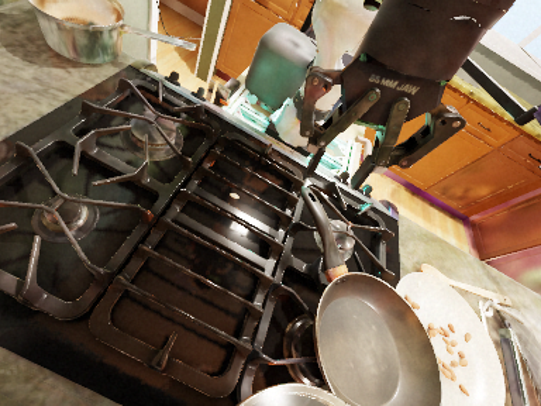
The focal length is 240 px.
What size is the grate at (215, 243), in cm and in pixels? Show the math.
Real span ≈ 45.5 cm
Edges: (153, 369), (265, 146)
Apparent span = √((265 − 153)² + (369 − 146)²) = 250 px
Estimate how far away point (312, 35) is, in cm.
87.9
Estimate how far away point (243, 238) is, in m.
0.456
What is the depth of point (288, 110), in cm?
75.4
